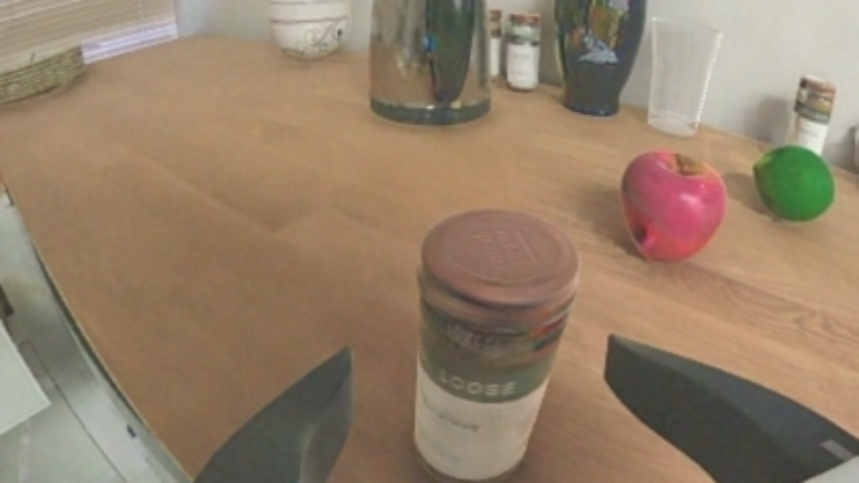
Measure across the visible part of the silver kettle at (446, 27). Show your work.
Real size: about 13.5 cm
Edge pixels: (370, 27), (490, 27)
Size in pixels = 490 - 370 = 120 px
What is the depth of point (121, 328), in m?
0.26
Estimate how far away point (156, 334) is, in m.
0.25
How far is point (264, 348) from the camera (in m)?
0.25
